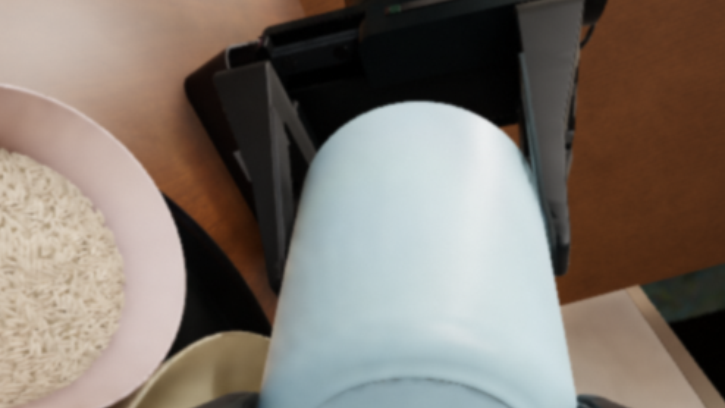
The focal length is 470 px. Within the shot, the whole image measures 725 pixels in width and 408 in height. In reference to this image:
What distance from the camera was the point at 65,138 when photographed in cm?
21.1

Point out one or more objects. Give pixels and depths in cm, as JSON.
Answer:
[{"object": "light blue cup", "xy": [439, 297], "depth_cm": 7.3}, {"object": "pink dish", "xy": [12, 110], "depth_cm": 19.0}]

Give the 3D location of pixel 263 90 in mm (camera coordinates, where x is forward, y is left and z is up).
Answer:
(159, 32, 37)

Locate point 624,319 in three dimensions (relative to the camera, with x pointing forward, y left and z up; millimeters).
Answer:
(763, -446, -196)

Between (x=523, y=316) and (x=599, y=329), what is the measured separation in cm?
81.1

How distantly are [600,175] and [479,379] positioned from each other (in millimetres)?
809

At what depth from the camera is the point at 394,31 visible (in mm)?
155

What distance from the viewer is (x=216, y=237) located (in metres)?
0.354

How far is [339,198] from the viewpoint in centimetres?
10.5

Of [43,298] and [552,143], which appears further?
[43,298]

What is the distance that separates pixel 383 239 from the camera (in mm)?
86

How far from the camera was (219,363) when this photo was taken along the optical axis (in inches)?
10.50

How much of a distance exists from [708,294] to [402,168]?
37.15 inches

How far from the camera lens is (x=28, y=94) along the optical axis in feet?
0.613

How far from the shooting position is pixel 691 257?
31.17 inches

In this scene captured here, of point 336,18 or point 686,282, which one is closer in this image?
point 336,18

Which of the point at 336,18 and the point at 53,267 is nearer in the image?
the point at 336,18

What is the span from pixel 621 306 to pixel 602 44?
44.4cm
